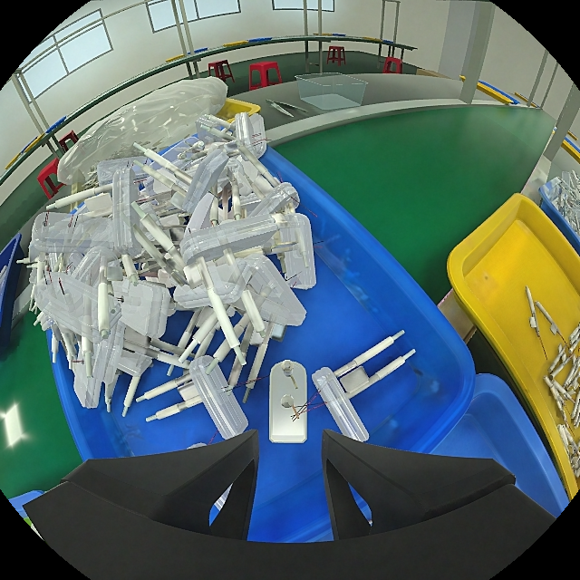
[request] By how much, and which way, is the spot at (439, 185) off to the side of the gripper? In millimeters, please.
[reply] Right by 207mm.
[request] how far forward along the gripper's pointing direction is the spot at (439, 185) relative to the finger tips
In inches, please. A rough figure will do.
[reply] About 7in.
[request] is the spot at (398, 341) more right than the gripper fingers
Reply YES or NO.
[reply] YES.
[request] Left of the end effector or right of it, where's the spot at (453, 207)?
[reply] Right.
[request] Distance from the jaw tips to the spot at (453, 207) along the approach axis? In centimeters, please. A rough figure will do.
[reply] About 15cm.
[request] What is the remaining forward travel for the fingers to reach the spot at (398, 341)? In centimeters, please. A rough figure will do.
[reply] About 6cm.
